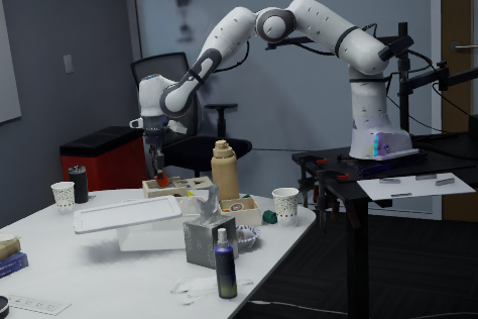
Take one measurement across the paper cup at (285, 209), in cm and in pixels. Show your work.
True span ≈ 13.4 cm
Edges: (285, 188), (285, 226)
Apparent span = 226 - 188 = 38 px
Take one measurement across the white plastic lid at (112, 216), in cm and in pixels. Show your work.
True span ≈ 34.1 cm
Edges: (73, 223), (179, 205)
Apparent span = √((179 - 73)² + (223 - 205)²) = 108 px
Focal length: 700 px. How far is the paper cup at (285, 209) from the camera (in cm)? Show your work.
Depth = focal length × true span / apparent span = 700 × 13.4 / 38 = 246.8 cm
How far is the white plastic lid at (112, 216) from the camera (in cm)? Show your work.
Depth = focal length × true span / apparent span = 700 × 34.1 / 108 = 221.0 cm
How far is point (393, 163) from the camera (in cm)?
229.9
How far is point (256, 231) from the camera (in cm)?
221.4
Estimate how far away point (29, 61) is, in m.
4.028
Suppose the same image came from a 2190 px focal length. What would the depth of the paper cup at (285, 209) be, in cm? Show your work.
Depth = focal length × true span / apparent span = 2190 × 13.4 / 38 = 772.3 cm
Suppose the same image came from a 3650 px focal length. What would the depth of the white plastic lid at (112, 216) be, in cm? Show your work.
Depth = focal length × true span / apparent span = 3650 × 34.1 / 108 = 1152.5 cm
